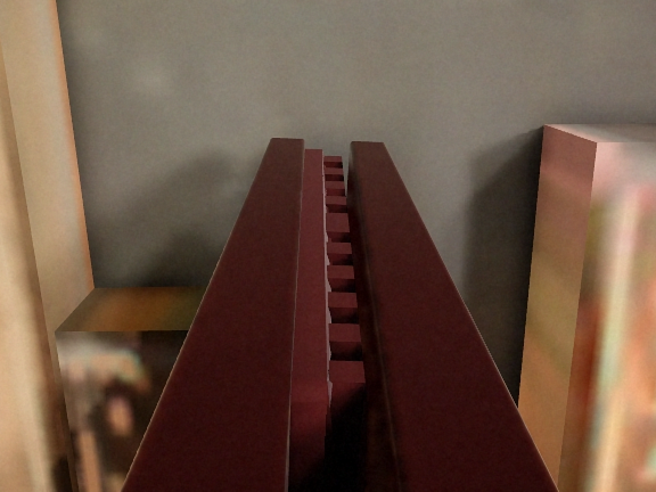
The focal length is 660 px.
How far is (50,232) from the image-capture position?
0.276ft

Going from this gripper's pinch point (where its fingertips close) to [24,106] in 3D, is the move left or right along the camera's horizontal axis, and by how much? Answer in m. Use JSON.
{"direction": "left", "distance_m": 0.036}

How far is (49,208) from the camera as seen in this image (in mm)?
84

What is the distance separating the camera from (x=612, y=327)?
8.3 centimetres

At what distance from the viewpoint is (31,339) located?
0.270 ft

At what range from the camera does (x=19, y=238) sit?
79 mm

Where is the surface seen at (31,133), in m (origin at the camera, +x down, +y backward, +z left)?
(-0.014, -0.079, 0.036)

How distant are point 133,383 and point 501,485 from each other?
67mm

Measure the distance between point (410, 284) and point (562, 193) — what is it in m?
0.050

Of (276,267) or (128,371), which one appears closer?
(276,267)

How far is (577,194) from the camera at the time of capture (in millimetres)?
82

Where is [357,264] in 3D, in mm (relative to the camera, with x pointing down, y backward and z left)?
(2, -58, -3)

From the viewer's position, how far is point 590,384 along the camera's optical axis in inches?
3.37

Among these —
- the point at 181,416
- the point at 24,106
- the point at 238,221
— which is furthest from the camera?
the point at 24,106

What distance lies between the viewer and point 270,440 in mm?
31

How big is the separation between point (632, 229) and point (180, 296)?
0.061 m

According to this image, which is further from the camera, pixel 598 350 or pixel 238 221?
pixel 598 350

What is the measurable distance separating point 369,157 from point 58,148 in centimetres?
4.5

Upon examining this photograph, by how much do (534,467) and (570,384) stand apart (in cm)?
6.0

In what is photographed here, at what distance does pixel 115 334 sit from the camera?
0.084 meters

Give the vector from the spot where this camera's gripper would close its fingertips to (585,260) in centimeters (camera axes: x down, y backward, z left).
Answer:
(0.3, -0.2, -3.2)

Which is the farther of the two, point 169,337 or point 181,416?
point 169,337

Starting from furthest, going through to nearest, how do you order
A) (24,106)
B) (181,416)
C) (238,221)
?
1. (24,106)
2. (238,221)
3. (181,416)

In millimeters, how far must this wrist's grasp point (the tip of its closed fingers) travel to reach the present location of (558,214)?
33

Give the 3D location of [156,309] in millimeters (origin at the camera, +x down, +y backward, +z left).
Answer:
(9, -91, 24)
